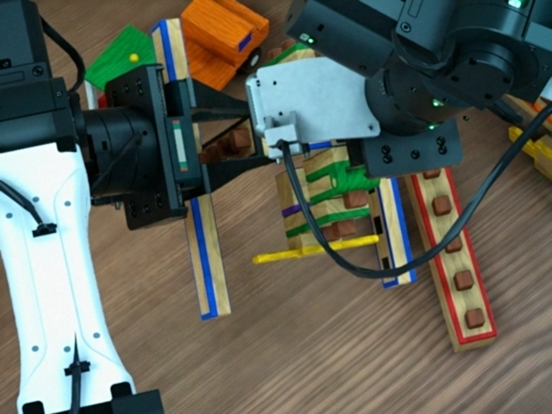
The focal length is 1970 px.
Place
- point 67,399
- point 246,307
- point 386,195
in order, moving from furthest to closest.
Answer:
point 246,307
point 386,195
point 67,399

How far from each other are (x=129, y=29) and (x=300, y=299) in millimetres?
259

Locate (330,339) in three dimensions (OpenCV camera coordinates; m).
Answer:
(0.044, 0.107, 1.584)

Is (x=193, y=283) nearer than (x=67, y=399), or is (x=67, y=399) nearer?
(x=67, y=399)

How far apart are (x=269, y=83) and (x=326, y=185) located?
0.483ft

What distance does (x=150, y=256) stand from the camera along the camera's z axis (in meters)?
1.622

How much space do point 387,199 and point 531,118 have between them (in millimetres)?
247

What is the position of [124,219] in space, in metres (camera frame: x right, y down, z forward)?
(-0.126, 0.010, 1.639)

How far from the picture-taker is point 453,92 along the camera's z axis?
112.8 cm

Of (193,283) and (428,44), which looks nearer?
(428,44)

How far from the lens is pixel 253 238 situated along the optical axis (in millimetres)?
1629

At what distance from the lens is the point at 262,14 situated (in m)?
1.742

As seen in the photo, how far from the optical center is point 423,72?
114.9cm

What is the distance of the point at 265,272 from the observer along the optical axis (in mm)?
1614

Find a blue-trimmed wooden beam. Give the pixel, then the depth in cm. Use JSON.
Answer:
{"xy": [206, 290], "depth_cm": 144.1}

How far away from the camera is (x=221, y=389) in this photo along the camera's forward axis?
1562 millimetres

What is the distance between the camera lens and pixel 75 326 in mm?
1067

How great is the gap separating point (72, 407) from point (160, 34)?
0.488 meters
